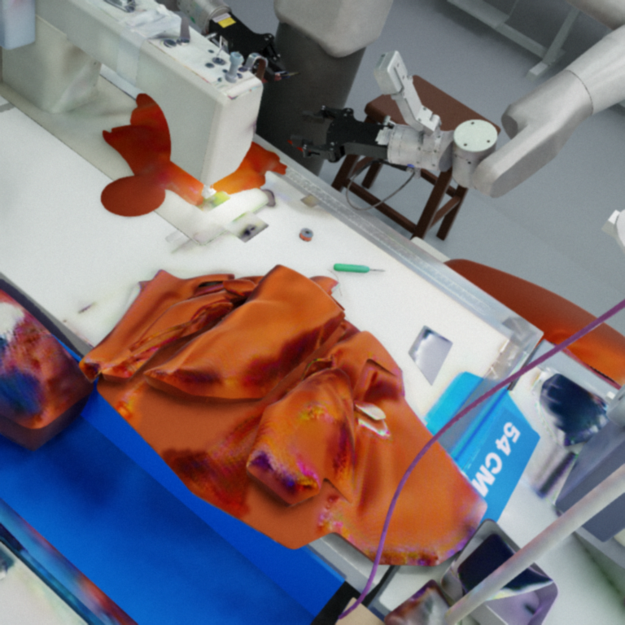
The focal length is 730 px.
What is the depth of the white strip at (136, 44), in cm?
101.1
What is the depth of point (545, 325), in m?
1.381
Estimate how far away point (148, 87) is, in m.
1.008
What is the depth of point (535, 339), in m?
1.142
